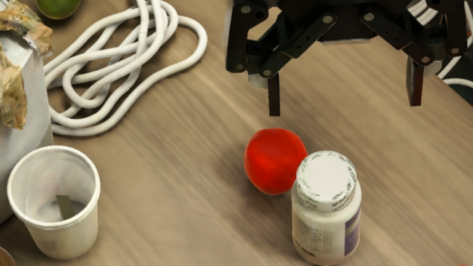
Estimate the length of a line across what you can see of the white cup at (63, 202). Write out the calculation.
Physical size: about 8.0 cm
Endpoints: (29, 152), (92, 244)
Size in the image = sqrt((92 - 29)^2 + (244 - 152)^2) = 112 px
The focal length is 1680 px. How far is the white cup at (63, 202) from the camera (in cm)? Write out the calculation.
Depth = focal length * physical size / size in the image = 1680 * 8.0 / 112 = 120.0 cm
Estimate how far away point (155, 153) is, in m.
1.199
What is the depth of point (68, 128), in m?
1.206
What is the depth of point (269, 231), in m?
1.162
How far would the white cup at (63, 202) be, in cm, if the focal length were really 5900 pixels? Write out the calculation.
Depth = focal length * physical size / size in the image = 5900 * 8.0 / 112 = 421.4 cm
